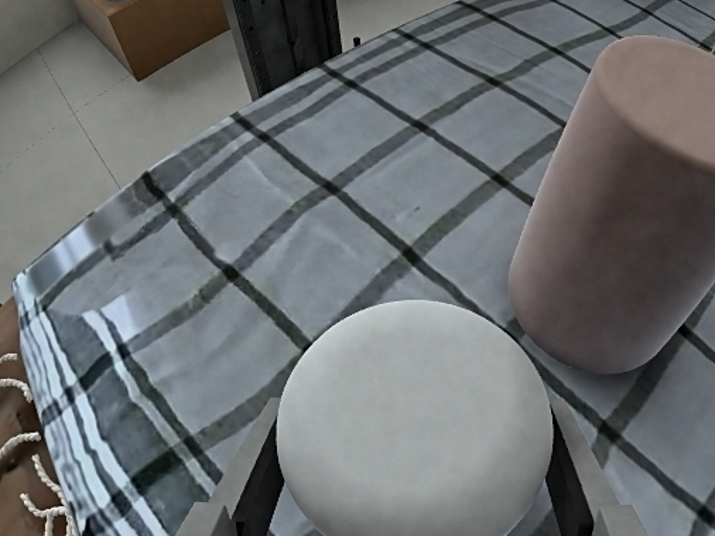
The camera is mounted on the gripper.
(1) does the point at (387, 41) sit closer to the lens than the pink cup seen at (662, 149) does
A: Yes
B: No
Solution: B
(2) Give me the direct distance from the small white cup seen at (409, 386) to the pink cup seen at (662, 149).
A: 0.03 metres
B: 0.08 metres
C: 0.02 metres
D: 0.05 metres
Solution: B
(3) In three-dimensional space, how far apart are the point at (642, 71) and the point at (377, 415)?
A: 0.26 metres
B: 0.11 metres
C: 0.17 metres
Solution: B
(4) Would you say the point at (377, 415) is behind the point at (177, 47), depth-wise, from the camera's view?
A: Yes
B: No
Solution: B
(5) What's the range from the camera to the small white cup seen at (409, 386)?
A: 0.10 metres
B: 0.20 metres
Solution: A
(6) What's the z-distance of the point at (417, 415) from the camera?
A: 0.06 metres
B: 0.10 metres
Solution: B
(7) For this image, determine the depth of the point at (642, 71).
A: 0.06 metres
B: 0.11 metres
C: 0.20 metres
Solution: B
